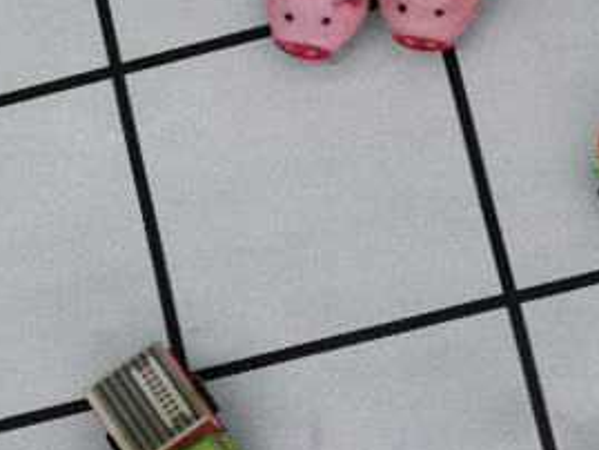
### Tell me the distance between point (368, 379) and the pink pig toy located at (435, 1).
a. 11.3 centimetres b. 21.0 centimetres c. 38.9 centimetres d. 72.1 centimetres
a. 11.3 centimetres

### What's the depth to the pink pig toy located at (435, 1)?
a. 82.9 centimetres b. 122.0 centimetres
a. 82.9 centimetres

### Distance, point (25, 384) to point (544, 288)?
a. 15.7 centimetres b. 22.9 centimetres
a. 15.7 centimetres

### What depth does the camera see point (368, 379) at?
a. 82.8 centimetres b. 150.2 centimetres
a. 82.8 centimetres

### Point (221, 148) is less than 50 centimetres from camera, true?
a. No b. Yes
a. No

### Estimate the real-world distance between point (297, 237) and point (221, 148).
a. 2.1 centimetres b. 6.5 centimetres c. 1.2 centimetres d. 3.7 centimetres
d. 3.7 centimetres

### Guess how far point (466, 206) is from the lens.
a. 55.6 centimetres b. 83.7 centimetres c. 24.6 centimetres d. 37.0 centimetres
b. 83.7 centimetres

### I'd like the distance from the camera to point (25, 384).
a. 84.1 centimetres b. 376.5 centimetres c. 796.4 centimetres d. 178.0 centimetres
a. 84.1 centimetres

